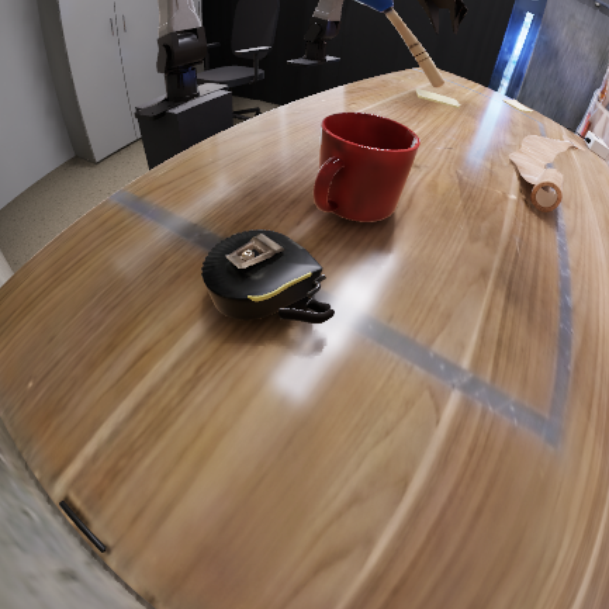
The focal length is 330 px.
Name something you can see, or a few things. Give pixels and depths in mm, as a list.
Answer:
- black tape measure [238,276]: 208 mm
- office chair [242,52]: 1634 mm
- tan wrap [528,159]: 469 mm
- red mug [372,187]: 258 mm

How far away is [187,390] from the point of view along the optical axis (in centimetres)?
19.1

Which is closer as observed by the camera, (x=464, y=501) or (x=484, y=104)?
(x=464, y=501)

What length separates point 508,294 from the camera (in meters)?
0.26

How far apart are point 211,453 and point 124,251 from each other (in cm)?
19.5

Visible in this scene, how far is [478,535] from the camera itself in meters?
0.14

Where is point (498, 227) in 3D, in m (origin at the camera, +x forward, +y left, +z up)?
(0.319, -0.220, 0.091)

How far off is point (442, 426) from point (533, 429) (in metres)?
0.08

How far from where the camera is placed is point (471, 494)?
157mm

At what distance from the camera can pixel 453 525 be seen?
146 millimetres

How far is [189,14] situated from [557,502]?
2.537ft

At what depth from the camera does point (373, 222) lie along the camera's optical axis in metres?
0.30

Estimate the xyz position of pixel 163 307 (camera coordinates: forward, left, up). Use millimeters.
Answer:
(227, 105, -1)

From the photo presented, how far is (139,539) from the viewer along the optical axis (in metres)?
0.13

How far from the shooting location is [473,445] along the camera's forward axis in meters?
0.18

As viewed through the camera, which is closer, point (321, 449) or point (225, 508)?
point (225, 508)

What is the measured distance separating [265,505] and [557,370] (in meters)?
0.25

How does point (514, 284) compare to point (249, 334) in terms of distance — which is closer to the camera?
point (249, 334)
